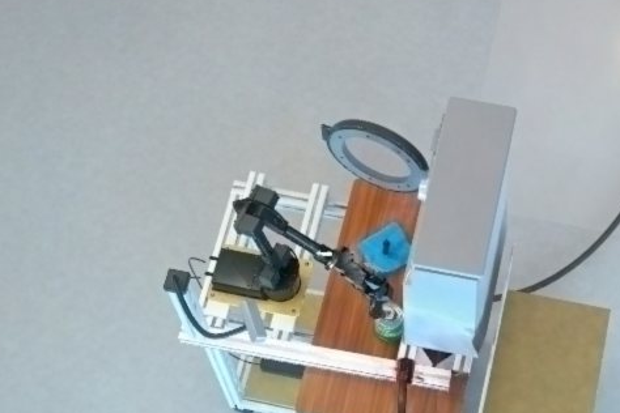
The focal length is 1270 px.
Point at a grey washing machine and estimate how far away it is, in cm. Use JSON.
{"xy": [467, 231], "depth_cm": 245.6}
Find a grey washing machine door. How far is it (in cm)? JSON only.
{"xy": [365, 153], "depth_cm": 282.4}
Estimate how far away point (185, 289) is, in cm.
258.3
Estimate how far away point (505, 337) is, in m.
3.053
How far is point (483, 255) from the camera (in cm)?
243.6
